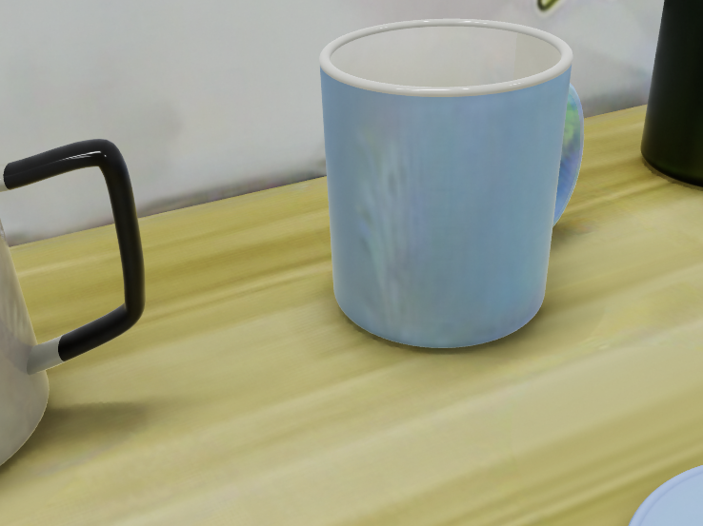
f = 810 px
Straight-line distance, pixel (x=339, y=104) to the blue mug at (x=490, y=118): 5 cm.
Pixel (x=697, y=485) has a depth from the camera of 21 cm.
Between the blue mug at (x=490, y=118) and pixel (x=233, y=0), the one lying at greater depth is pixel (x=233, y=0).
Measured from the camera, pixel (x=339, y=104) is 25 cm away.
The Euclidean distance from pixel (x=454, y=242) to pixel (x=12, y=157) measures 20 cm.
The camera sees pixel (x=438, y=36) at a depth of 30 cm.
As the crow flies, pixel (x=697, y=485) to pixel (x=233, y=0) is 27 cm.
Measured point to point, pixel (x=438, y=36) and pixel (x=106, y=215) are 17 cm apart.
